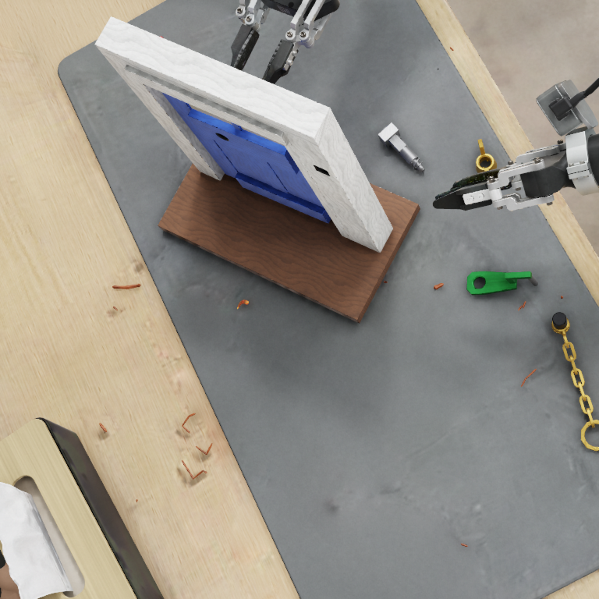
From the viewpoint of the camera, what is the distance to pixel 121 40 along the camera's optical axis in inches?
48.22

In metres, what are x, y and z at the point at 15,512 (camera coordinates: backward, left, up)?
(-1.369, 0.282, -0.212)

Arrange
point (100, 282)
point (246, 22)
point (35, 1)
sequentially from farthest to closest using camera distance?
1. point (35, 1)
2. point (100, 282)
3. point (246, 22)

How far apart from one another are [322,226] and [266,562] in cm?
35.7

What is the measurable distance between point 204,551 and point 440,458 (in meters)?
0.261

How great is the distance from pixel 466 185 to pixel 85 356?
48.7 cm

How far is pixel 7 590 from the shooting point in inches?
84.34

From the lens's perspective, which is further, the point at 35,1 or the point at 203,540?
the point at 35,1

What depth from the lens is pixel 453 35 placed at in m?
1.514

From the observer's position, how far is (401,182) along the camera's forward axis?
1477 millimetres

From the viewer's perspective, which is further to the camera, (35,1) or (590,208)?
(590,208)

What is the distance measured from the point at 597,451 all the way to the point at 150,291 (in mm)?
511

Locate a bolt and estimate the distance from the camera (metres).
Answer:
[407, 154], 1.470 metres

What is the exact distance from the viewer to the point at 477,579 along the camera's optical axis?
52.83 inches

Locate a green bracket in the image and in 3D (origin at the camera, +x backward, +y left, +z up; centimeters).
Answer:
(504, 285), at (-140.6, -20.9, 1.5)

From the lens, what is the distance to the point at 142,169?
61.24 inches

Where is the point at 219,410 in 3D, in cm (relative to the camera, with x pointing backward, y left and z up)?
(-145.3, 8.4, -11.7)

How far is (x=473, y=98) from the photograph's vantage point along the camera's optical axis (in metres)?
1.484

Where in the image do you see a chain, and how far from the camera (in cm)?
[559, 317], 136.0 cm

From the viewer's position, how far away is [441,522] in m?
1.366
